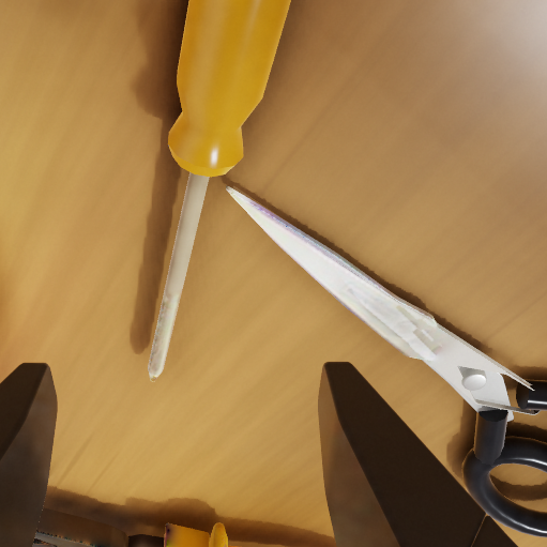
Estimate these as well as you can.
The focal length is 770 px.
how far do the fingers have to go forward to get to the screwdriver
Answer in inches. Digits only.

1.7

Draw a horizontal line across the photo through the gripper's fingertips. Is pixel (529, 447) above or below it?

Below.

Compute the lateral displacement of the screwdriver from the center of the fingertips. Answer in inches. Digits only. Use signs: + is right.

0.3

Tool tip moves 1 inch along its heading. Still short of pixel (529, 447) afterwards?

Yes.

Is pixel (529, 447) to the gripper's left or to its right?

right

